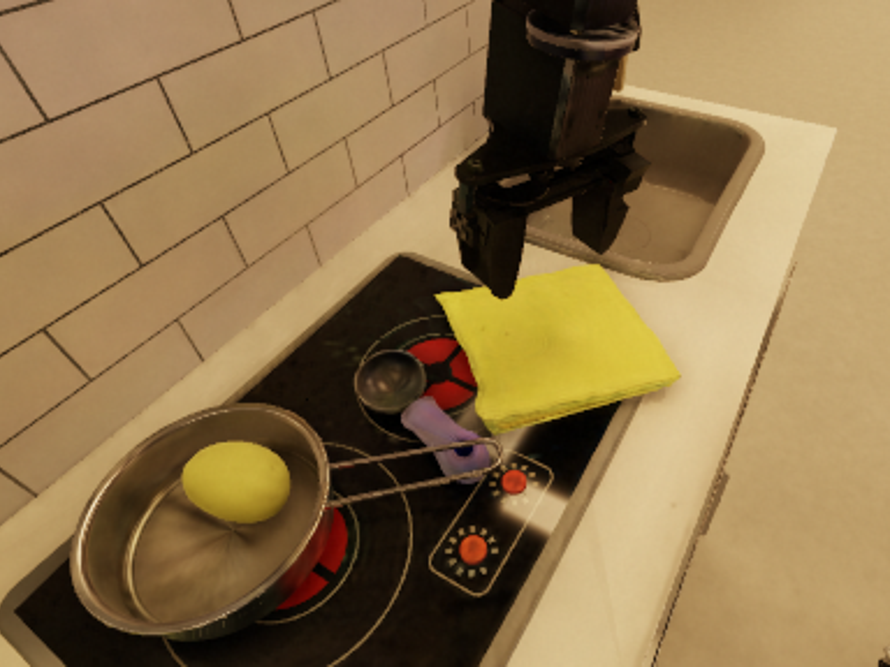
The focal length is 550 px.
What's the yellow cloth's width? 0.104 meters
